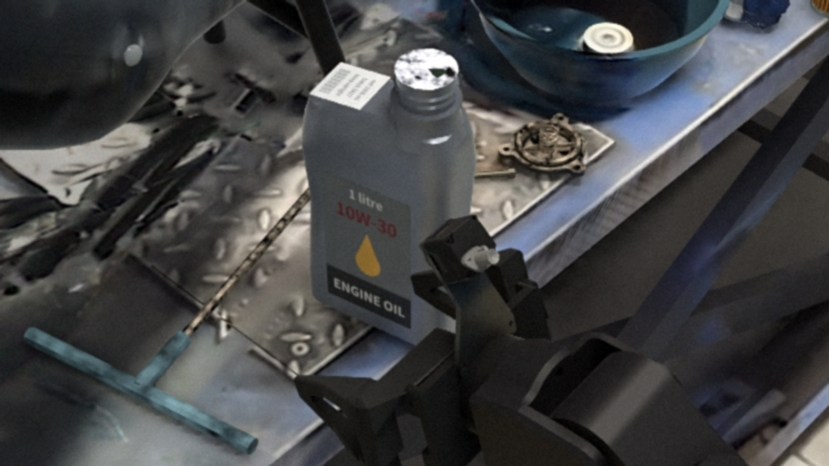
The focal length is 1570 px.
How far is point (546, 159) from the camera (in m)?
1.258
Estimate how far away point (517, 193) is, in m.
1.242
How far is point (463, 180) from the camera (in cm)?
102.7
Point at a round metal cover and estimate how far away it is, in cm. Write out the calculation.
Position in the image: (562, 150)
Opposite edges: (500, 145), (585, 145)
Apparent size = 585 - 500 = 85 px
True size ≈ 6.8 cm
Depth = focal length · true size / apparent size = 1570 · 6.8 / 85 = 125.6 cm
